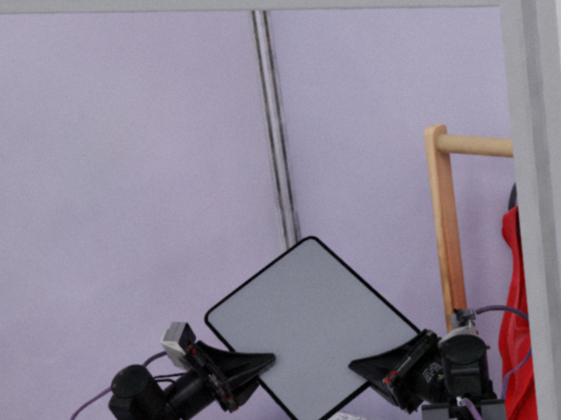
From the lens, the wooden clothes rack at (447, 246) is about 2.14 m away.
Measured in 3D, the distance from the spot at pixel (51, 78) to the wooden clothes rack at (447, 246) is 0.67 m.
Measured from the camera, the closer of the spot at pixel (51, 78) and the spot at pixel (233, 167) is the spot at pixel (51, 78).
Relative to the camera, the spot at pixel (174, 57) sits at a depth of 2.29 m.
